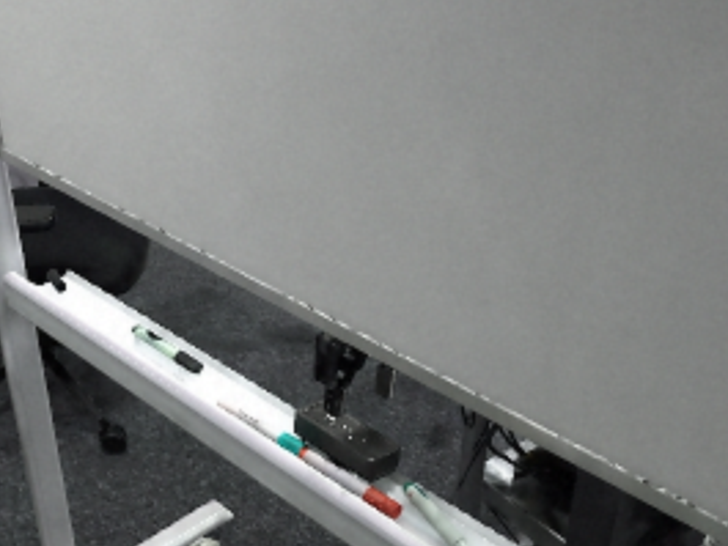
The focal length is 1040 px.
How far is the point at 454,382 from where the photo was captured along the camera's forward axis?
0.921 meters

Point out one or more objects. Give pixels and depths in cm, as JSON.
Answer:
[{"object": "black whiteboard eraser", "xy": [369, 445], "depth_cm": 114.2}]

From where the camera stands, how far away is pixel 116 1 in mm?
1058

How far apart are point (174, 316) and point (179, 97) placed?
1891 millimetres

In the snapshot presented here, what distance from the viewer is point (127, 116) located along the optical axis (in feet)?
3.695

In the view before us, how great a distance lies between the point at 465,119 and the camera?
802 millimetres

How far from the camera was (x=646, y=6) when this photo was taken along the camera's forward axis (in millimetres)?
671

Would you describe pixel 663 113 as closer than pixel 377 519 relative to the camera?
Yes

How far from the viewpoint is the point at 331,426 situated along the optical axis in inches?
46.01

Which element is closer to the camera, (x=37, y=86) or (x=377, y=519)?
(x=377, y=519)

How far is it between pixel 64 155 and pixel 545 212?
69.6cm

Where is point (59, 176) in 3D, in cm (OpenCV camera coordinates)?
(-38.4, -12.2, 129.0)

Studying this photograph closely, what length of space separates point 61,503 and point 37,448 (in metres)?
0.138

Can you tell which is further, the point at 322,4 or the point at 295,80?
the point at 295,80

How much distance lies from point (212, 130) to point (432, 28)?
1.021 ft

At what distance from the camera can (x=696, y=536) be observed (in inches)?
66.00

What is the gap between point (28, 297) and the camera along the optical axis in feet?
4.747

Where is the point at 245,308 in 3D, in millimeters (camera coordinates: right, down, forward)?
(-334, 101, 2926)
